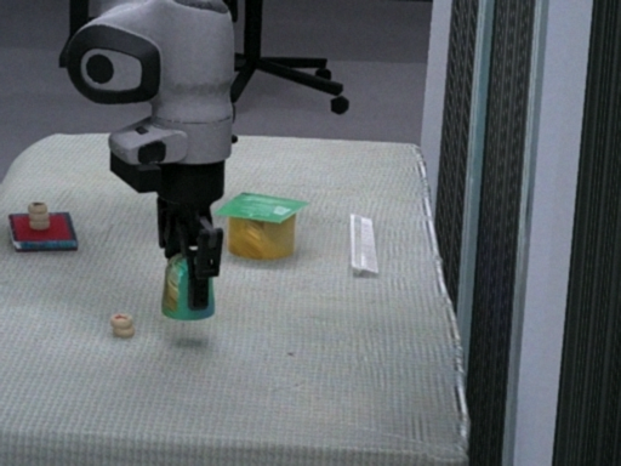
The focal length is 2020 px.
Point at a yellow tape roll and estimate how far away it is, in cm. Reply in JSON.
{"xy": [272, 242], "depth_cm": 255.8}
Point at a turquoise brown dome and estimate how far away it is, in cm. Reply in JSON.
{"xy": [177, 296], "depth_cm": 223.4}
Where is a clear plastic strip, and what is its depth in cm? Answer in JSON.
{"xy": [364, 259], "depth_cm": 255.5}
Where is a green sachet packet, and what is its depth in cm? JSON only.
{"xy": [248, 209], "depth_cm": 256.8}
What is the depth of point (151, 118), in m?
2.20
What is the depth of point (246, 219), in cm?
255.0
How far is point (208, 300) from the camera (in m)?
2.23
